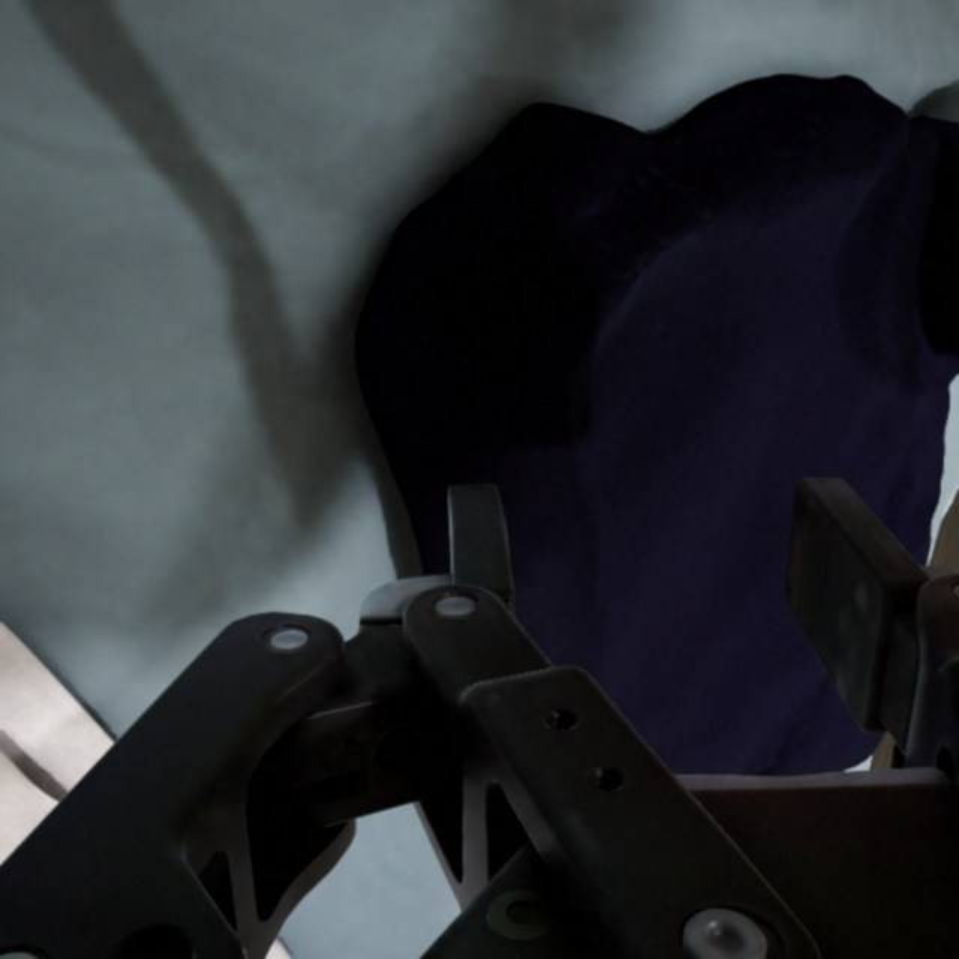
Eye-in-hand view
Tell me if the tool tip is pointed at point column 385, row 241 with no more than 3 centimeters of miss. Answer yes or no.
No

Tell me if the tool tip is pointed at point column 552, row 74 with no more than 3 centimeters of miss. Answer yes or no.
No

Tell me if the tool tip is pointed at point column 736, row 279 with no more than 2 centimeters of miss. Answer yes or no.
No

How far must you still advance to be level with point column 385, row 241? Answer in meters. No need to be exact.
0.05 meters

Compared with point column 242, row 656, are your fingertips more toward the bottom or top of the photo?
Top

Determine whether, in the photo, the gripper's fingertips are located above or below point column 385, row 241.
Below

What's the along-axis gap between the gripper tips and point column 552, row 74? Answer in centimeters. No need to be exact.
7 centimeters

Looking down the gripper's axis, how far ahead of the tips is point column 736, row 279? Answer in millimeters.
72 millimeters

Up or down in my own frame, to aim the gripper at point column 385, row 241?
Up

